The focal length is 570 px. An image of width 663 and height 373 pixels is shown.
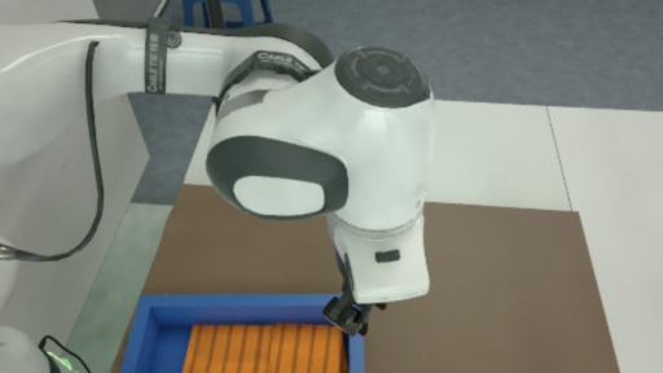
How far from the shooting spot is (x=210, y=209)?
1.146 meters

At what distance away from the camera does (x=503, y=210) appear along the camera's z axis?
1.130 metres

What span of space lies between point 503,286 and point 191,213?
0.616 meters

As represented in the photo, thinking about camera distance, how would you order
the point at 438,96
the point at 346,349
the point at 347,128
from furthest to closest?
the point at 438,96, the point at 346,349, the point at 347,128

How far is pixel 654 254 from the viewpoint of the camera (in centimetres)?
105.5

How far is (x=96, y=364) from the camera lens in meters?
1.723

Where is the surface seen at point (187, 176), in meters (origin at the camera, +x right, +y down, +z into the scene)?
(-0.310, -0.021, 1.213)

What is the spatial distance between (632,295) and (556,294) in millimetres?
134

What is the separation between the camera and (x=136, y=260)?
1975mm

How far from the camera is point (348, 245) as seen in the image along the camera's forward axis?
18.87 inches

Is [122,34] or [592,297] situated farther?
[592,297]

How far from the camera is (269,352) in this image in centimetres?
92.4

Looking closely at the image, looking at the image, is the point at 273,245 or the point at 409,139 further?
the point at 273,245

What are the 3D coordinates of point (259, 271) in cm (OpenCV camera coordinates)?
(-13.3, 15.7, 104.6)

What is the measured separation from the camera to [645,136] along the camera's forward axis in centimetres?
126.6

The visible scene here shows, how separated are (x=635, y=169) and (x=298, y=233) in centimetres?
72.8

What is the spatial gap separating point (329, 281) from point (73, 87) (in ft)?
2.166
